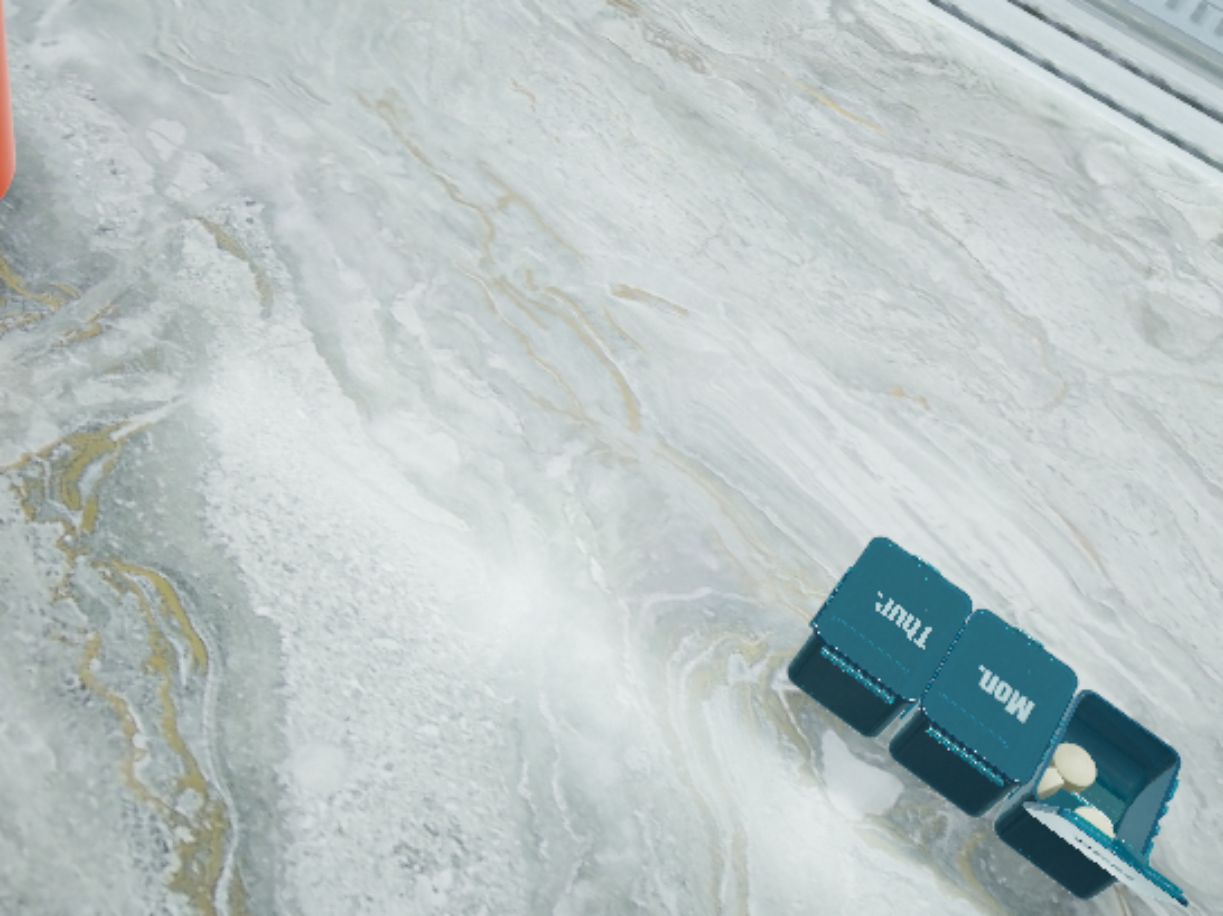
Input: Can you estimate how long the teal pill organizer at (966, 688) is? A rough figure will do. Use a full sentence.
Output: The overall length of the teal pill organizer at (966, 688) works out to 3 inches.
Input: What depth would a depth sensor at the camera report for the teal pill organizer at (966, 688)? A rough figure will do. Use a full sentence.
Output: The distance from the camera to the teal pill organizer at (966, 688) is 14 inches.
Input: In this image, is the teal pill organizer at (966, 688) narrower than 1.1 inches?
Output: No.
